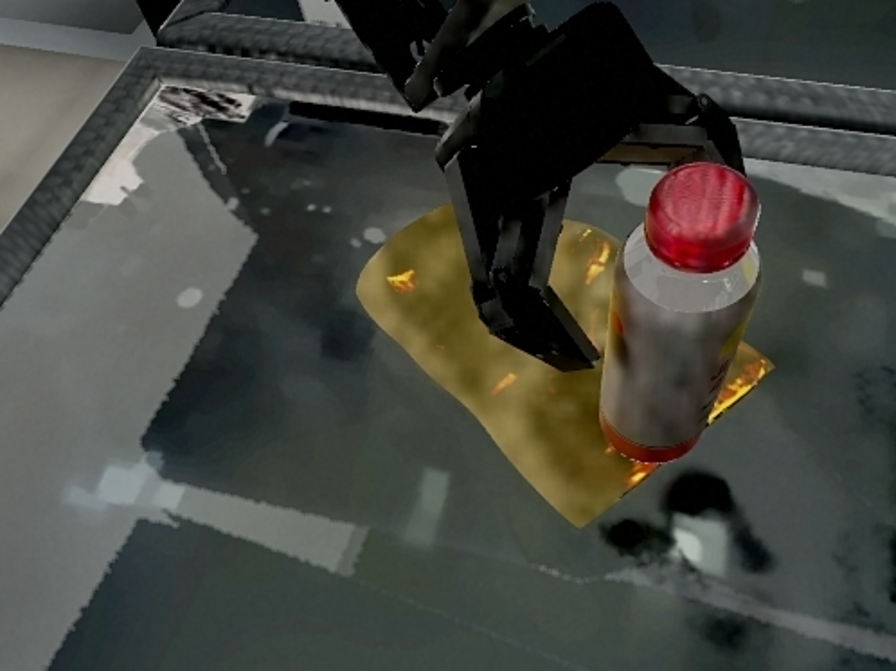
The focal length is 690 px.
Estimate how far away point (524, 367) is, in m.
0.445
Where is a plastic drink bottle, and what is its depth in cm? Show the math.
Pixel: (652, 394)
Edge pixels: (606, 335), (731, 358)
Span in pixels = √((731 - 606)² + (358 - 335)²) = 127 px
True span ≈ 5.8 cm
Distance from the camera = focal length × true span / span in pixels = 690 × 5.8 / 127 = 31.5 cm
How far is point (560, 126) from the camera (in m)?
0.264
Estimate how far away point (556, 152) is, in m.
0.264
